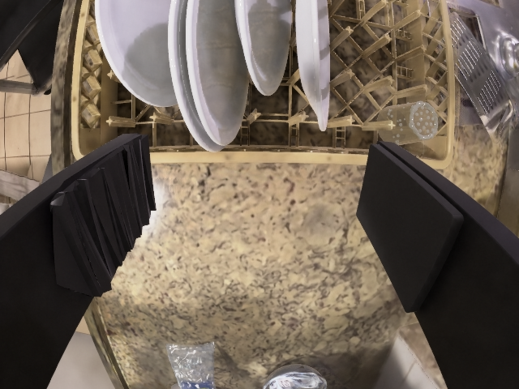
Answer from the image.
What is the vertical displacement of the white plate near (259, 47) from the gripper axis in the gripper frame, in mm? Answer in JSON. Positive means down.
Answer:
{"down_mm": -58}
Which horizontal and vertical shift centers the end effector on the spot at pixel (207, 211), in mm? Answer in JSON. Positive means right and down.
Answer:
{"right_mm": -81, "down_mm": 171}
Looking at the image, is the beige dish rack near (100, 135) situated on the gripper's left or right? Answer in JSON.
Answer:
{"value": "left"}
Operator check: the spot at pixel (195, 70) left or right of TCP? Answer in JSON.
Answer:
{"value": "left"}
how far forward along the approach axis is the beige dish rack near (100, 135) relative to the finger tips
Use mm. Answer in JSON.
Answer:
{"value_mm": 232}
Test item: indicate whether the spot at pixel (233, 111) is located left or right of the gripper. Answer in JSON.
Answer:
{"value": "left"}
